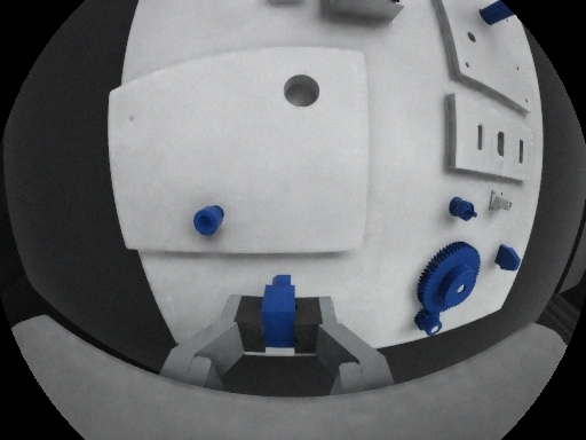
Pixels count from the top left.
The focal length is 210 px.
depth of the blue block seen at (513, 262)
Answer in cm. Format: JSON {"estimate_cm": 10.6}
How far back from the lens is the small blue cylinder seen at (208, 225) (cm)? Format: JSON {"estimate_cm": 9.4}
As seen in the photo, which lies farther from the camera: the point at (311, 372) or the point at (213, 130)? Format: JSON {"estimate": "point at (311, 372)"}
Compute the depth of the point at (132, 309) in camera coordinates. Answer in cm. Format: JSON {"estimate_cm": 15.5}
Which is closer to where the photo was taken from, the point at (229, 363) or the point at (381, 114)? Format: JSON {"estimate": "point at (229, 363)"}
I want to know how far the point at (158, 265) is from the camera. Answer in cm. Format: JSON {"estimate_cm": 12.9}
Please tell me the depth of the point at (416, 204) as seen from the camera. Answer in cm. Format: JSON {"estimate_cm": 11.5}
